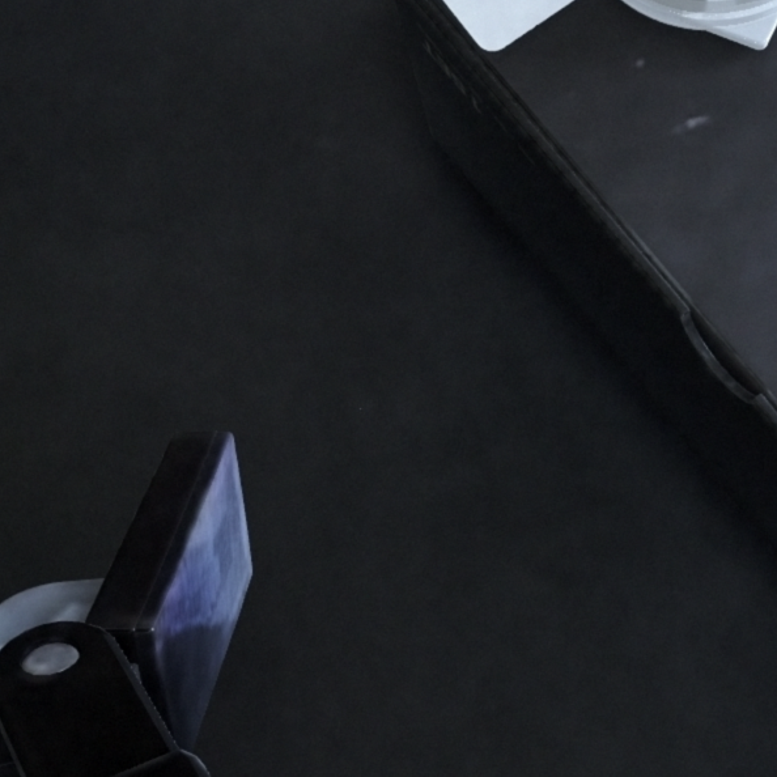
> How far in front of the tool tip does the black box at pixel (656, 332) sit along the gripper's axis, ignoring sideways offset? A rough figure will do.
10 cm forward.
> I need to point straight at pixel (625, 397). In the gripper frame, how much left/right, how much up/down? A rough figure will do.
In gripper coordinates, pointing the fingers straight at pixel (625, 397) calls for a shift of 1 cm to the right and 7 cm down.
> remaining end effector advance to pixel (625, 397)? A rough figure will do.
13 cm or so.
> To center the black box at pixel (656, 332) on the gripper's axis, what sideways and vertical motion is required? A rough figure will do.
Go 2 cm to the right and 4 cm down.
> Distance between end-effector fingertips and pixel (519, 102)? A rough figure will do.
Roughly 11 cm.
